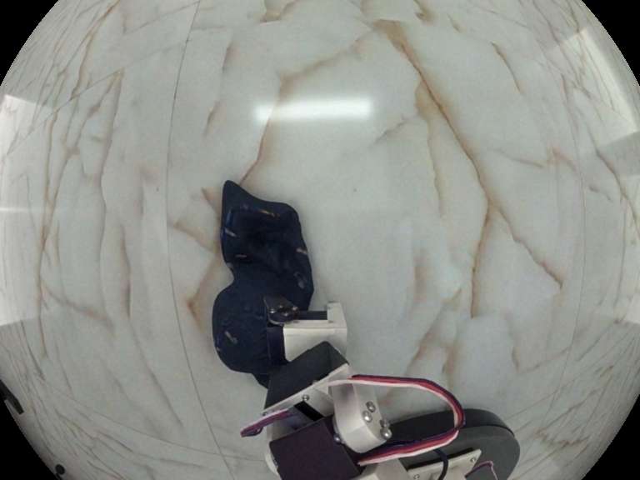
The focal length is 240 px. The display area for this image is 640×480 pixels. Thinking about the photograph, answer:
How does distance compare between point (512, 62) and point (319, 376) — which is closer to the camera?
point (319, 376)

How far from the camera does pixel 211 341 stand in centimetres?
23.7

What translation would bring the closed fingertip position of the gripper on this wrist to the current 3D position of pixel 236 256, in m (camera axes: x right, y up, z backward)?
(-0.067, 0.045, -0.011)

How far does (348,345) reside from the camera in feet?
0.78

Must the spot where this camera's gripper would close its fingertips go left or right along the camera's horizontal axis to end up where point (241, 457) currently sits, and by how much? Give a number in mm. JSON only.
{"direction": "left", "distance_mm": 105}

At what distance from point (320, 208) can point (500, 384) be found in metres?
0.35

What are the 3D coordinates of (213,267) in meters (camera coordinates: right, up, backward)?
(-0.109, -0.028, -0.234)

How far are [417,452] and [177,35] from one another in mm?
464

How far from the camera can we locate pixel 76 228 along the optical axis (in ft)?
0.77

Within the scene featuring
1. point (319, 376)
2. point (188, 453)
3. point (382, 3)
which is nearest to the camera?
point (319, 376)

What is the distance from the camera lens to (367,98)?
0.740ft

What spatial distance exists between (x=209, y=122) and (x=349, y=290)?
23.2 centimetres

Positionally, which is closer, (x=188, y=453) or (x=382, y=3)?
(x=382, y=3)

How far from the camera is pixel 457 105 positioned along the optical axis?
22.5cm

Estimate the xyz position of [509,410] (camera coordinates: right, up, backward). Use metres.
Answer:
(0.308, -0.277, -0.242)

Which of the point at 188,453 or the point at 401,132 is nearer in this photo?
the point at 401,132

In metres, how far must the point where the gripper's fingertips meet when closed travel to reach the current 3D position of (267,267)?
0.06

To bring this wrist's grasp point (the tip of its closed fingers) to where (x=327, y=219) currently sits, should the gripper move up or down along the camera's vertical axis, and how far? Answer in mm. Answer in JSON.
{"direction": "up", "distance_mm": 80}

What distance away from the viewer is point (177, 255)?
234mm

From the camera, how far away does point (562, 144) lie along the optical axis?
0.735 ft

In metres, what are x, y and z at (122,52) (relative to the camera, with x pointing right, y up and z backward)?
(-0.323, 0.307, -0.221)

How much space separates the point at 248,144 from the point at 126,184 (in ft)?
0.56

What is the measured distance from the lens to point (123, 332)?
0.24 m

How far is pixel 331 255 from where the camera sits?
233 millimetres

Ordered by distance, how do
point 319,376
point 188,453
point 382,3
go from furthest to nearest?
point 188,453 > point 382,3 > point 319,376

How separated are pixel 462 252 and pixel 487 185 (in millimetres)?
85

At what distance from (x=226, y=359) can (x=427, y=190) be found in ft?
0.85
